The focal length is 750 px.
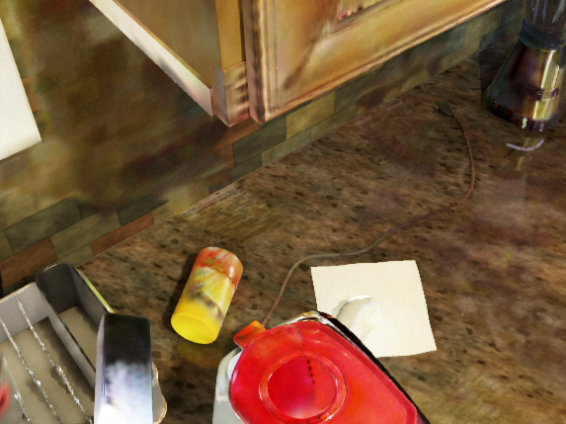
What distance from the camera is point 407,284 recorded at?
1055 millimetres

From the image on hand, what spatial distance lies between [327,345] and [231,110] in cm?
33.4

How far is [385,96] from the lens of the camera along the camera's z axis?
1315mm

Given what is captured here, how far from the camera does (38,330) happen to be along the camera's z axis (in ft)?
3.159

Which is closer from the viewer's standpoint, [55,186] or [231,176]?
[55,186]

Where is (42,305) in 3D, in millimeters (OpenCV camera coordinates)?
(-308, 120, 960)

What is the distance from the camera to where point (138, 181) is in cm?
106.1

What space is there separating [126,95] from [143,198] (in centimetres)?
18.6

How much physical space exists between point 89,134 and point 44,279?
19.0 centimetres

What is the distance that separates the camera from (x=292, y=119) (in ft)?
3.912

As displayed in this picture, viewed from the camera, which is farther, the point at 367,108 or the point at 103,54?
the point at 367,108

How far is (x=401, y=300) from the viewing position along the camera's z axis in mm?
1037

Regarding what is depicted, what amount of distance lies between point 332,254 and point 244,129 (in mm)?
231

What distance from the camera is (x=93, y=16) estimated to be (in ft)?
2.800

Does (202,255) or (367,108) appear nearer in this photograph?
(202,255)

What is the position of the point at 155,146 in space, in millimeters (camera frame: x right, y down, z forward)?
(-177, -91, 1041)

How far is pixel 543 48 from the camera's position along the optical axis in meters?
1.194
